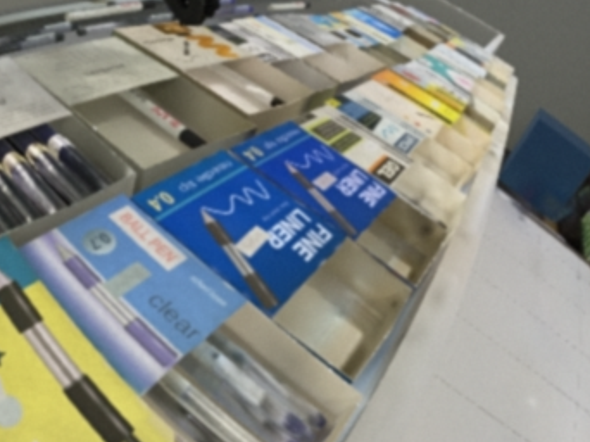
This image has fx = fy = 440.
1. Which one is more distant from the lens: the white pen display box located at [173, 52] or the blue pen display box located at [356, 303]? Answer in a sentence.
The white pen display box is the more distant one.
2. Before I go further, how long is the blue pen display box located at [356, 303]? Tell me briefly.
Somewhere around 14.8 cm.
